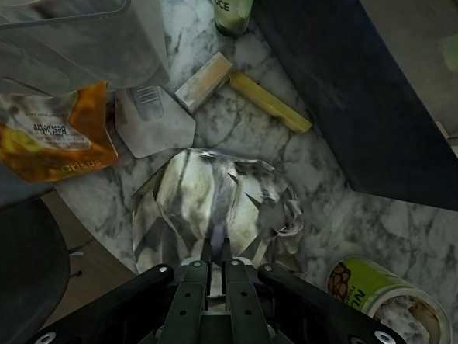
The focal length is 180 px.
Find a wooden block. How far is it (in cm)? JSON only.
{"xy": [202, 92], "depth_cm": 21.2}
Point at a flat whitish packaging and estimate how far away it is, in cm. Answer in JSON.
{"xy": [152, 107], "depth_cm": 22.8}
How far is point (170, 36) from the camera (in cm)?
24.8
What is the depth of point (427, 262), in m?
0.23
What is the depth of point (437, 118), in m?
0.24
